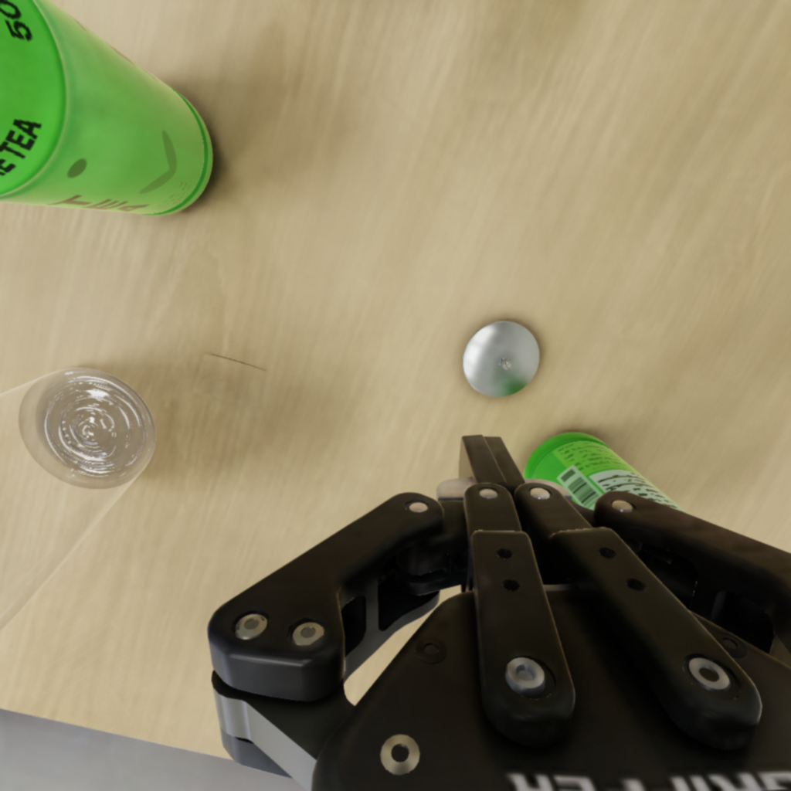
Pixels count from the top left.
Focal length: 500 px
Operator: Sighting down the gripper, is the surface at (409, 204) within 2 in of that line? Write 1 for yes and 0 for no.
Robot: 0
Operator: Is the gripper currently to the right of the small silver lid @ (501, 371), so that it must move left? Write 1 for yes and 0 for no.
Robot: 0
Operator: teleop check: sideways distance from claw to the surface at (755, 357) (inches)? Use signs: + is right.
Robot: 8.8
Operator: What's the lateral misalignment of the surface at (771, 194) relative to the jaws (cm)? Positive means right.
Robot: 20.8
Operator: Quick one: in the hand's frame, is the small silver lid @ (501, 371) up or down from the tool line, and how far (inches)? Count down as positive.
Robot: 0.5
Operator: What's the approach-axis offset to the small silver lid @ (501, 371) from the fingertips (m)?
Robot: 0.152
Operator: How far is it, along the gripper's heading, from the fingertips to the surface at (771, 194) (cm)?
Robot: 17.4
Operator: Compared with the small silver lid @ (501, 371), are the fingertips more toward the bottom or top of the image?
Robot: bottom
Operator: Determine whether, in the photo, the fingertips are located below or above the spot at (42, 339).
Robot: below
